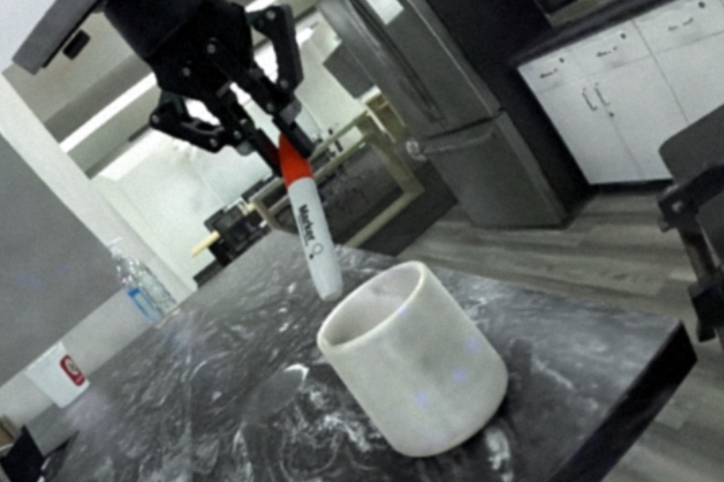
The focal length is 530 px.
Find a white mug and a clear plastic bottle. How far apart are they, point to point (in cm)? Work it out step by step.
White mug: pixel (376, 341), depth: about 30.1 cm
Clear plastic bottle: pixel (143, 298), depth: about 156.6 cm
Difference across the image: about 58.7 cm
Depth difference = 156.6 - 30.1 = 126.5 cm
Straight-line distance = sqrt(difference across the image^2 + depth difference^2) = sqrt(58.7^2 + 126.5^2) = 139.5 cm
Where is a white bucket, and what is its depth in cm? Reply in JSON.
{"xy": [61, 376], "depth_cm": 142.6}
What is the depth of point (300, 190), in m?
0.36
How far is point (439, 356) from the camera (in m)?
0.30
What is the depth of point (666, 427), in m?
1.10
